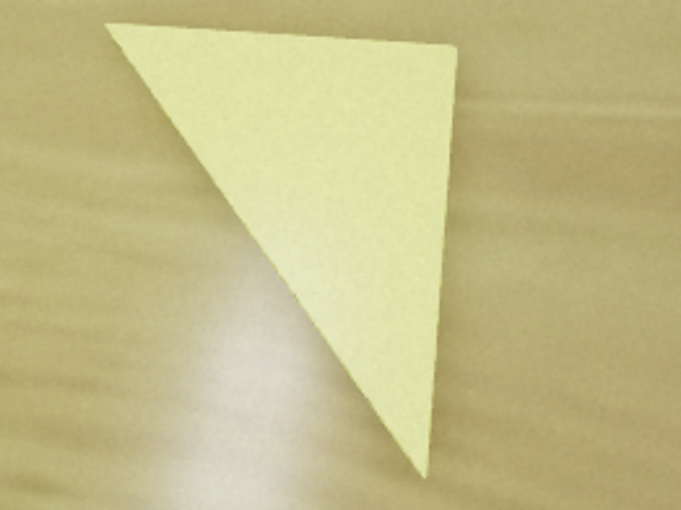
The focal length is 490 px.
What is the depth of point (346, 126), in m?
0.10
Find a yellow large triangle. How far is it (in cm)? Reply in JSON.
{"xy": [375, 165], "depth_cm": 9.8}
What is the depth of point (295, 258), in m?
0.09
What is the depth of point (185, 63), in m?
0.11
